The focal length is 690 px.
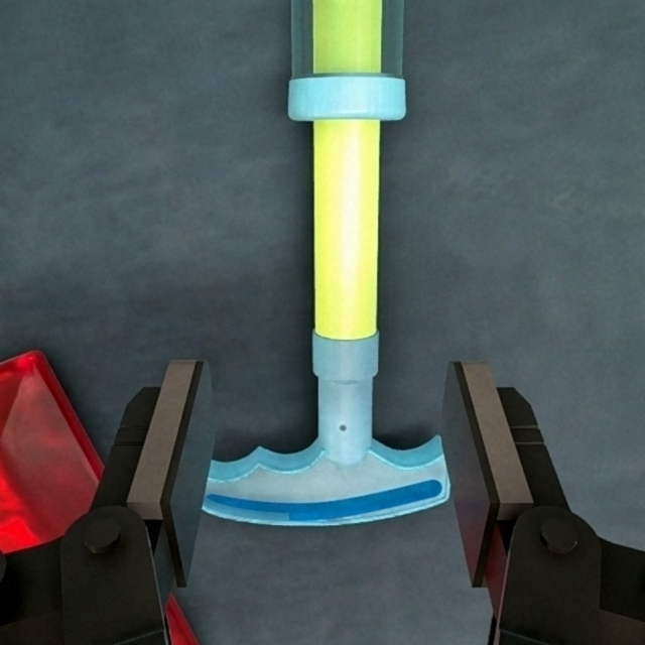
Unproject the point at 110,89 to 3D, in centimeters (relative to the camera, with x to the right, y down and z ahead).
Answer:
(-5.9, -6.5, 19.4)

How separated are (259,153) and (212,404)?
3.41 inches

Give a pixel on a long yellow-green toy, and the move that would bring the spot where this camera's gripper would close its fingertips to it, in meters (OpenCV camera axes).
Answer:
[341,91], offset (0.003, -0.072, 0.027)

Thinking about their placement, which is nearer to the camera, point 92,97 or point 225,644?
point 92,97

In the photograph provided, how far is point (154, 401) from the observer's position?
12.9 cm

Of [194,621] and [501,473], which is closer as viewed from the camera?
[501,473]

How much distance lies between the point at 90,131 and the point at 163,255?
0.040 m

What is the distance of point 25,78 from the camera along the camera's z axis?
0.193 meters

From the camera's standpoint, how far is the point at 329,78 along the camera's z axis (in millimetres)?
165

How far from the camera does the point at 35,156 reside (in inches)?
7.84

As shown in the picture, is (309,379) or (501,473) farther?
(309,379)

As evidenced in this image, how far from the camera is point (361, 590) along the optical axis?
0.777 feet

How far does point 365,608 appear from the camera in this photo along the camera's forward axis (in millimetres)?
239

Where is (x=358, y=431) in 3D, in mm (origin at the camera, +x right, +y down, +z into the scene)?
(10, 31, 198)

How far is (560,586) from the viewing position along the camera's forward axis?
93 mm

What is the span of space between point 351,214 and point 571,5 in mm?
84

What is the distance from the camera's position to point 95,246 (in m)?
0.206

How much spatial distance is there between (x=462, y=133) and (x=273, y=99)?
5.4cm
